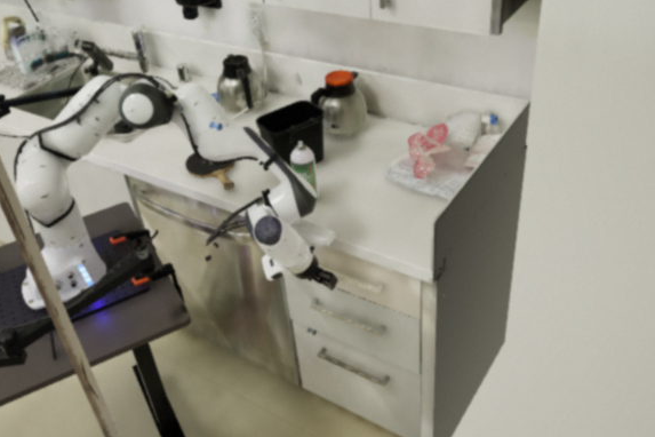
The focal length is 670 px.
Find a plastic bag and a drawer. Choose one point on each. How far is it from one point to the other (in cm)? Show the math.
Plastic bag: at (434, 160), depth ≈ 182.3 cm
Drawer: at (393, 394), depth ≈ 201.2 cm
Offset across the image ≈ 69.8 cm
Depth offset = 201.2 − 182.3 = 18.9 cm
Straight-line distance = √(offset across the image² + depth offset²) = √(69.8² + 18.9²) = 72.3 cm
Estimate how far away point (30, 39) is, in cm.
279.0
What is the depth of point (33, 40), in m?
2.80
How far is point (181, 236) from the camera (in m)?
2.22
